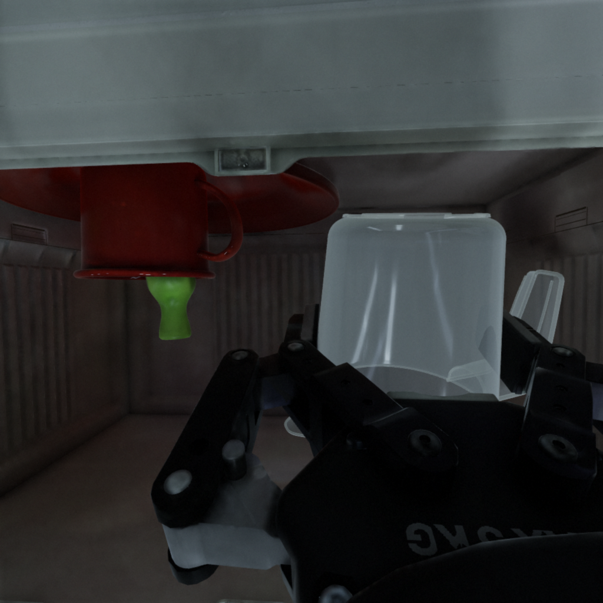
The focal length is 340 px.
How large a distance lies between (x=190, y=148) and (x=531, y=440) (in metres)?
0.15

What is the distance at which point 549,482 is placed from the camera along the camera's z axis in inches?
2.48

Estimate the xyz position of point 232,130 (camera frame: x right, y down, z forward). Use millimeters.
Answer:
(-26, -64, 126)

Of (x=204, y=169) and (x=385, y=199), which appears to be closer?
(x=204, y=169)

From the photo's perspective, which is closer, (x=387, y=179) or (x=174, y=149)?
(x=174, y=149)

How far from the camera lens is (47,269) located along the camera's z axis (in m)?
0.32

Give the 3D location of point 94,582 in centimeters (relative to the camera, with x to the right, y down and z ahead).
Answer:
(-11.5, 15.6, 18.6)

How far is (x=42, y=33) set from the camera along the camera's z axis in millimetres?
129

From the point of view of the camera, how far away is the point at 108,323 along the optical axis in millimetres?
406

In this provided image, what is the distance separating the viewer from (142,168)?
20.2 cm

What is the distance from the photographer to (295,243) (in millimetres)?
416

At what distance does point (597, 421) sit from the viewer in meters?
0.11

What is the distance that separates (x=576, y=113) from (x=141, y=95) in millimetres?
158

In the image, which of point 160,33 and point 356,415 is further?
point 160,33

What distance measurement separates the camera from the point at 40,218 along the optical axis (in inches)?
11.95

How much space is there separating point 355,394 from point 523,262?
0.33m

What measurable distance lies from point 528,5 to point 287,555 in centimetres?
18.2
